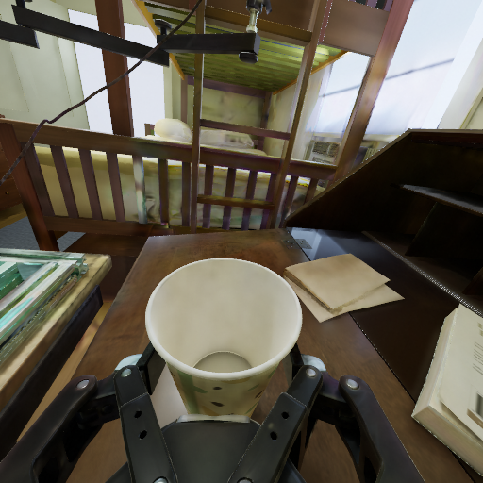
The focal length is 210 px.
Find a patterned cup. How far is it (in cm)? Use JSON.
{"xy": [203, 313], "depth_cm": 17.3}
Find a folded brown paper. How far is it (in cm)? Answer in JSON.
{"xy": [334, 288], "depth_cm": 31.1}
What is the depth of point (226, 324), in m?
0.185
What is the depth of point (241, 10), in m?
0.693
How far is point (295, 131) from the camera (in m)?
0.812
